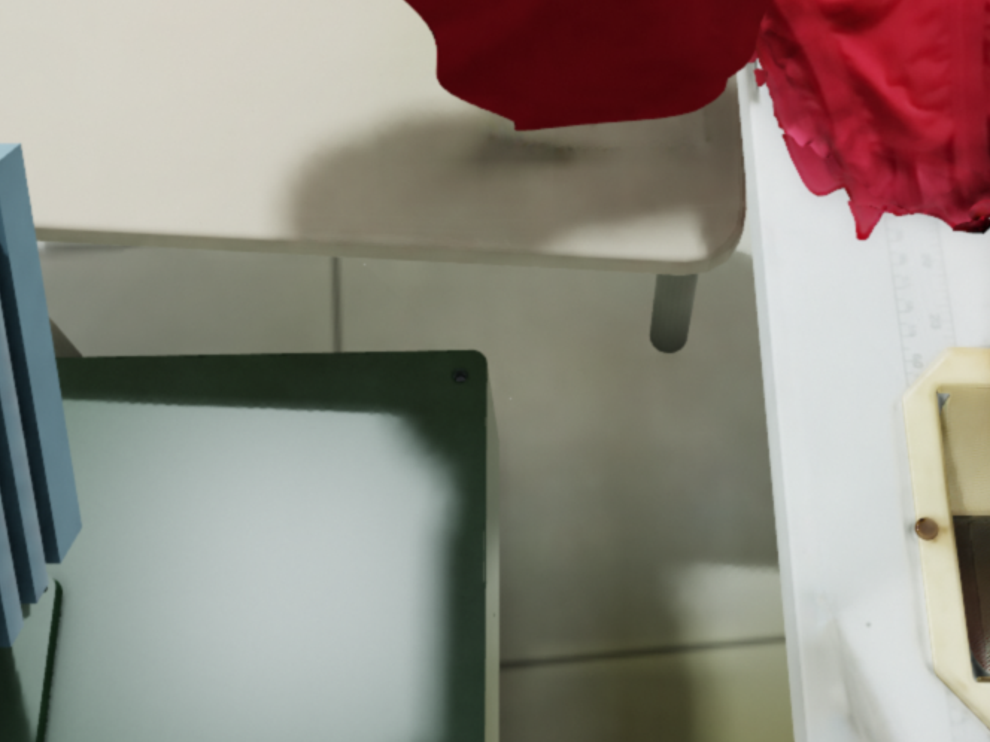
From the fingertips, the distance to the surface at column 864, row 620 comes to 17.5 inches.
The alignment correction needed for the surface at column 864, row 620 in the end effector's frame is 4.1 inches right and 10.2 inches down.
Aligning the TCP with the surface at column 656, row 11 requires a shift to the right.
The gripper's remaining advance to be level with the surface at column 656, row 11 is 11.5 inches.
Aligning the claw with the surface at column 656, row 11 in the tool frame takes 0.9 inches right and 1.5 inches down.
